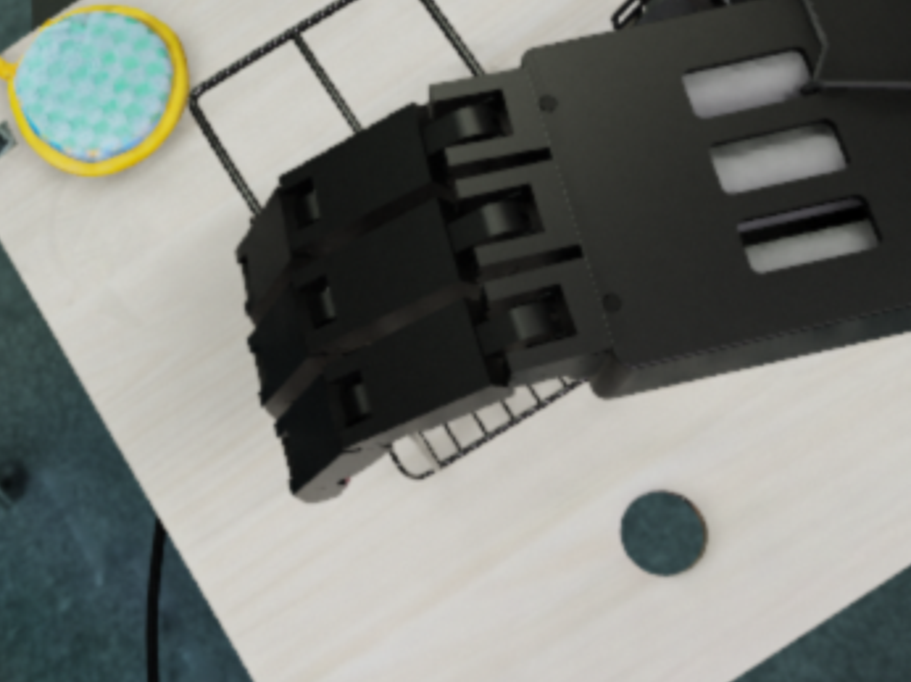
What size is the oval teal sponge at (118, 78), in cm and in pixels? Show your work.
Physical size ≈ 12.3 cm
Opposite edges: (18, 128), (181, 47)
Size in pixels = √((181 − 18)² + (128 − 47)²) = 182 px
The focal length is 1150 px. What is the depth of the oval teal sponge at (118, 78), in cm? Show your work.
Depth = focal length × physical size ÷ size in pixels = 1150 × 12.3 ÷ 182 = 77.7 cm
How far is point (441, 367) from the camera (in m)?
0.345
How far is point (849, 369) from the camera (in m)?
0.668
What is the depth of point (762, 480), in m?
0.664
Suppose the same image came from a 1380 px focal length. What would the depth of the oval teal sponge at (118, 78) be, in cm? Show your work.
Depth = focal length × physical size ÷ size in pixels = 1380 × 12.3 ÷ 182 = 93.3 cm
